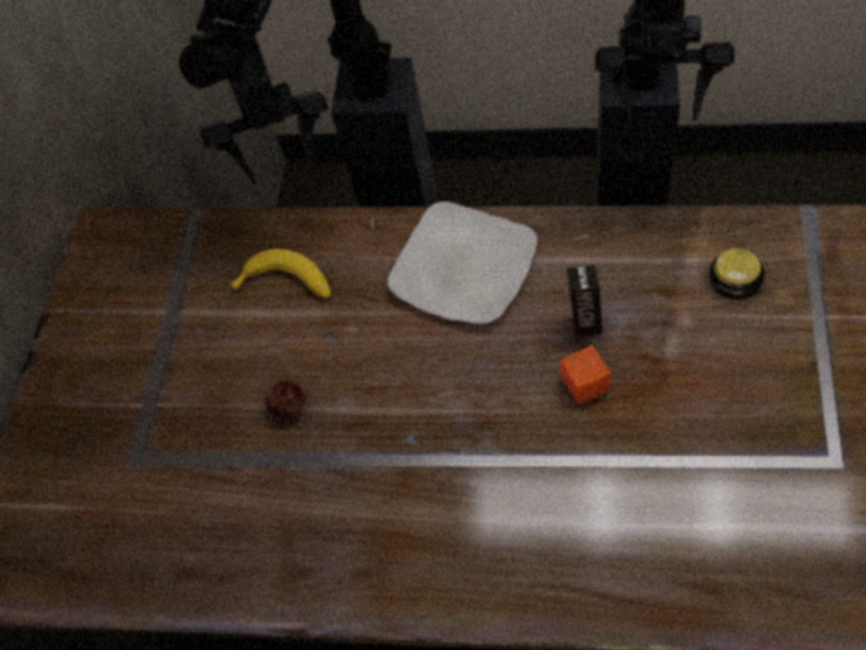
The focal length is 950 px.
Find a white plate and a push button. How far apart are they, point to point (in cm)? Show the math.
White plate: pixel (450, 285), depth ≈ 154.5 cm
Push button: pixel (738, 267), depth ≈ 147.2 cm
Difference in the image plane ≈ 45.1 cm
Depth difference = 154.5 − 147.2 = 7.3 cm
Straight-line distance = √(difference in the image plane² + depth difference²) = √(45.1² + 7.3²) = 45.7 cm
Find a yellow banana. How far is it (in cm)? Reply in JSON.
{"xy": [280, 262], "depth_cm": 156.6}
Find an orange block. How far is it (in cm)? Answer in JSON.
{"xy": [575, 367], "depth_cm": 139.4}
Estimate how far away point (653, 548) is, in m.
1.308
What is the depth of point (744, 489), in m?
1.338
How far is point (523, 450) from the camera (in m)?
1.396
